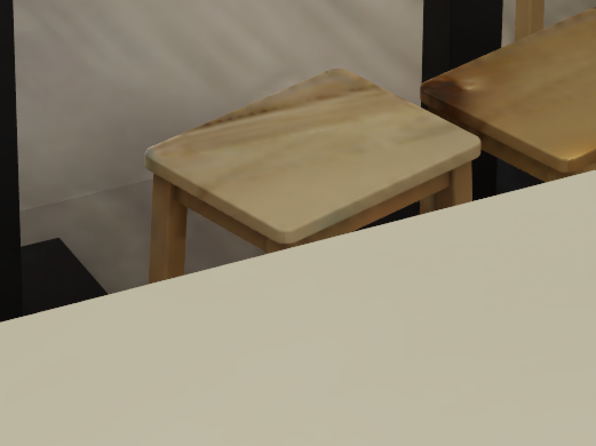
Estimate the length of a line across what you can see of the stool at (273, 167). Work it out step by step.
Physical span ≈ 35.9 cm
Opposite edges: (152, 199), (450, 122)
Span in pixels = √((450 − 152)² + (199 − 122)²) = 308 px
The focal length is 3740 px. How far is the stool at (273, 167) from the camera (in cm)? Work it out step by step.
Depth = focal length × physical span ÷ span in pixels = 3740 × 35.9 ÷ 308 = 435.9 cm
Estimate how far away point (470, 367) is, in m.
3.324
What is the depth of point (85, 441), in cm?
323.7
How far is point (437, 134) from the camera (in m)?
4.324
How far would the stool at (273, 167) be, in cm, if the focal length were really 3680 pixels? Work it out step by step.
Depth = focal length × physical span ÷ span in pixels = 3680 × 35.9 ÷ 308 = 428.9 cm
